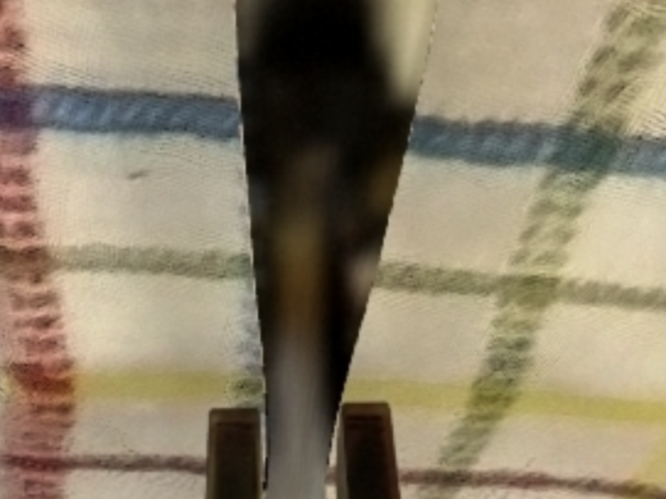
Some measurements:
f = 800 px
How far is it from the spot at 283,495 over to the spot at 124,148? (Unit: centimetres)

6.0

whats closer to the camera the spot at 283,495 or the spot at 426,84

spot at 426,84

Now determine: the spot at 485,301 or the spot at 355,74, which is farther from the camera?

spot at 485,301

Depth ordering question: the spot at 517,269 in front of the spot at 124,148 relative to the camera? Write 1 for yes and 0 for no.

0

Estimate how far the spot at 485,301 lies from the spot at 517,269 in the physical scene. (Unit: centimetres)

0.8

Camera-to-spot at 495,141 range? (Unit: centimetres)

11.8

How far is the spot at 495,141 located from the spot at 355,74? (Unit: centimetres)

4.5

